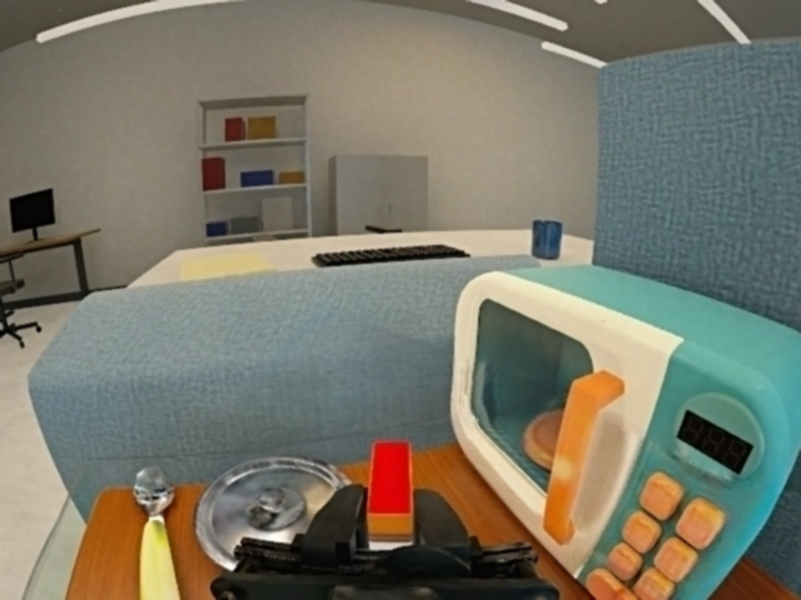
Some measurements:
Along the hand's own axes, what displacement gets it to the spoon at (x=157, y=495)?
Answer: 174 mm left / 47 mm down / 68 mm forward.
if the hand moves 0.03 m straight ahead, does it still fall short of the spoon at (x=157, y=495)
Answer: Yes.
